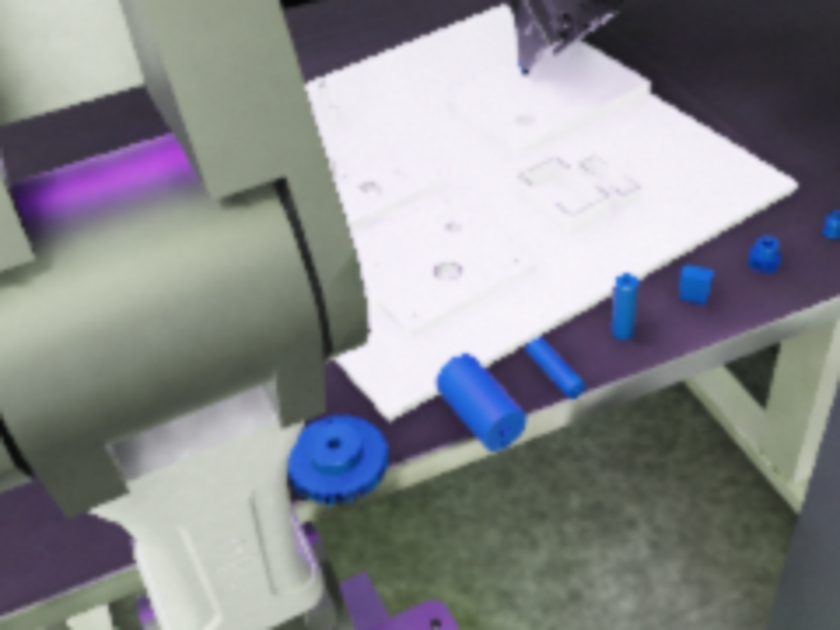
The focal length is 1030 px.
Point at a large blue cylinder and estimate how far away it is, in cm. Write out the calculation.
Pixel: (474, 407)
Opposite edges: (445, 364), (513, 440)
Apparent size = sqrt((513 - 445)^2 + (440 - 364)^2) = 102 px
Actual size: about 6.6 cm
Distance = focal length * actual size / apparent size = 1030 * 6.6 / 102 = 66.6 cm
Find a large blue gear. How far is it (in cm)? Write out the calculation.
Pixel: (344, 453)
Opposite edges: (337, 417), (337, 503)
Apparent size = 503 - 417 = 86 px
Actual size: about 5.4 cm
Distance = focal length * actual size / apparent size = 1030 * 5.4 / 86 = 64.7 cm
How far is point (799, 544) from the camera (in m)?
0.857
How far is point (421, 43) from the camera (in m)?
1.000
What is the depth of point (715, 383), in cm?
165.3
